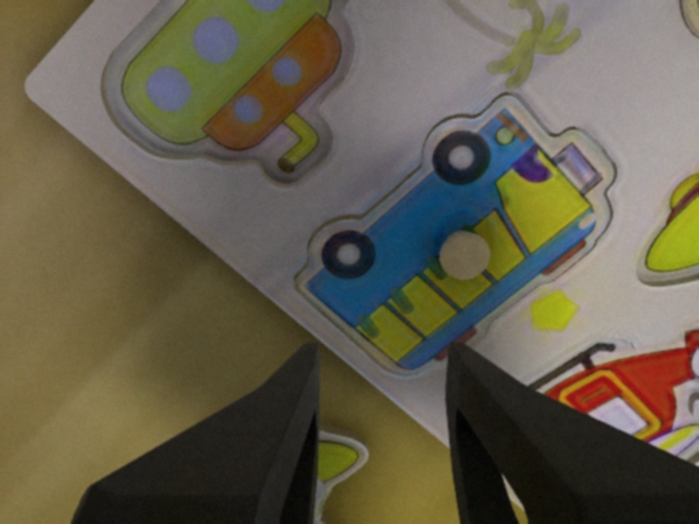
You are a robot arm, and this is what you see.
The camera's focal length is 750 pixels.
Need the camera-distance difference: the point at <569, 392> minus the point at <129, 502>. (in centimetres)
Answer:
13.7 centimeters
Need the camera-distance difference: the point at <161, 423> minus the point at <290, 161>. (in centimetres)
Answer:
3.6 centimeters
Need the camera-distance difference: the point at <346, 408> minus the point at <341, 74>. (in centimetres)
Answer:
4.3 centimeters
Estimate depth: the point at <270, 304>. (in centimetres)
Answer:
20.3 centimeters
What is the Euclidean distance between the point at <341, 74> and the point at <129, 502> (centimetres)?
Answer:
12.0 centimeters
Estimate the real-world distance between the point at <161, 423> and the point at <270, 304>. (in centimetres)
Answer:
5.1 centimeters
How far apart are the point at <569, 392> and the point at <346, 408> in real space, point to point (centimetres)?
Answer:
6.4 centimeters
